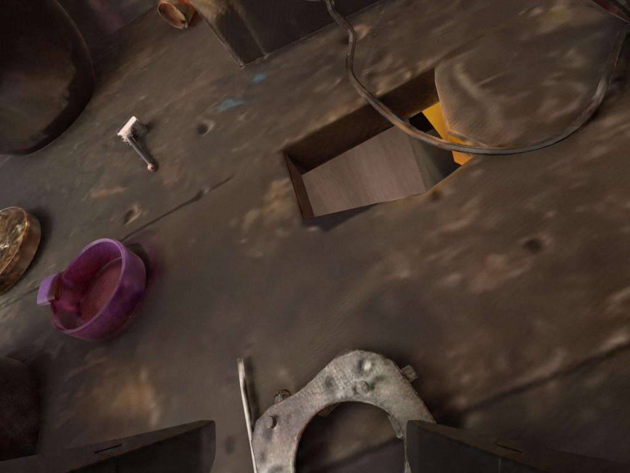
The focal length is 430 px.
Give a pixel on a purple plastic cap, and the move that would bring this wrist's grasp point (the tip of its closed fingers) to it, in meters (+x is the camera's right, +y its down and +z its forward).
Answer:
(83, 291), offset (-0.135, -0.024, 0.128)

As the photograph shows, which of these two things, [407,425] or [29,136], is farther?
[29,136]

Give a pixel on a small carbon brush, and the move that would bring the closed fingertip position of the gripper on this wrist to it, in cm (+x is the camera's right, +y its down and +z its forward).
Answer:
(135,127), offset (-12.9, -13.6, 18.9)

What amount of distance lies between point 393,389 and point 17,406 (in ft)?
0.629

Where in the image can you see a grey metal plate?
[271, 431]

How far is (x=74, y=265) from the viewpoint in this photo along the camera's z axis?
0.245 metres

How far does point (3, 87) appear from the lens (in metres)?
0.316

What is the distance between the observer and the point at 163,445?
0.290ft

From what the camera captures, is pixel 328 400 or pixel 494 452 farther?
pixel 328 400

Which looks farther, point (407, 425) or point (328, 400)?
point (328, 400)

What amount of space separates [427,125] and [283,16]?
0.362m

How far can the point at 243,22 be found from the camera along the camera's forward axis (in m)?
0.282

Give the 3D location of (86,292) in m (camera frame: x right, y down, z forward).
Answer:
(-0.134, 0.033, 0.252)

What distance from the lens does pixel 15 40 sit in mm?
311

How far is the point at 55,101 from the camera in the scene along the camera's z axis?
1.142ft

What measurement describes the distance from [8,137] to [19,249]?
0.116 metres

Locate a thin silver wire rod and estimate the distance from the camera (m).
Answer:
[249,425], 0.168 m

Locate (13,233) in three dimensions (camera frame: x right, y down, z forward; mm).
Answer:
(-218, -2, 310)

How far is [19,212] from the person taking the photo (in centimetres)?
32.2

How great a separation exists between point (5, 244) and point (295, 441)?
276 millimetres

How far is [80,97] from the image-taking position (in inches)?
14.62
